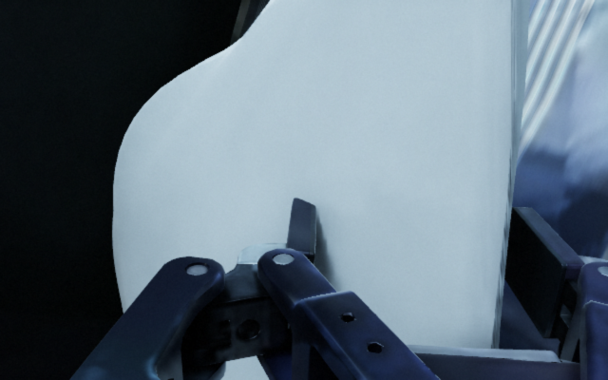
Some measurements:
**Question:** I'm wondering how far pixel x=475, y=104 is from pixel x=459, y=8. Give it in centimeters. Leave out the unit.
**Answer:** 2.3

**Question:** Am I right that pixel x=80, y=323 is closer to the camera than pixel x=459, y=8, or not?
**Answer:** no

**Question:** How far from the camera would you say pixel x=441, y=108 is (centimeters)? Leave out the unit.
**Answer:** 12.0

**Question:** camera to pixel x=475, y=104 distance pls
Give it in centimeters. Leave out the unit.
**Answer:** 11.2

